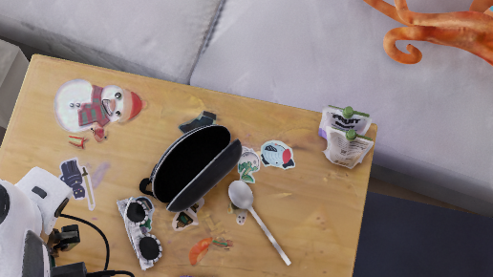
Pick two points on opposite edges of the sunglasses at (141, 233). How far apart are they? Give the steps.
True size ≈ 10.5 cm
Opposite edges: (128, 200), (153, 262)
Size in the image = √((153 - 128)² + (262 - 200)²) = 67 px
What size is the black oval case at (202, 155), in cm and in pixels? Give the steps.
True size ≈ 16.2 cm
Opposite edges: (158, 200), (228, 130)
Size in the image = √((228 - 158)² + (200 - 130)²) = 99 px
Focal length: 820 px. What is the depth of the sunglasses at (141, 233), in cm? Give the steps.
Depth = focal length · true size / size in the image = 820 · 10.5 / 67 = 128.5 cm
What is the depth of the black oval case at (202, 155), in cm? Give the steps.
Depth = focal length · true size / size in the image = 820 · 16.2 / 99 = 134.2 cm
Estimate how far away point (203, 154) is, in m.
1.375
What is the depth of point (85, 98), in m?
1.401
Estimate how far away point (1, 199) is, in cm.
95.3
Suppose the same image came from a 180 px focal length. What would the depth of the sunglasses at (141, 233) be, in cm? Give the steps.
Depth = focal length · true size / size in the image = 180 · 10.5 / 67 = 28.2 cm
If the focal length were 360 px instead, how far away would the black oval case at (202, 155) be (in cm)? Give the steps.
Depth = focal length · true size / size in the image = 360 · 16.2 / 99 = 58.9 cm
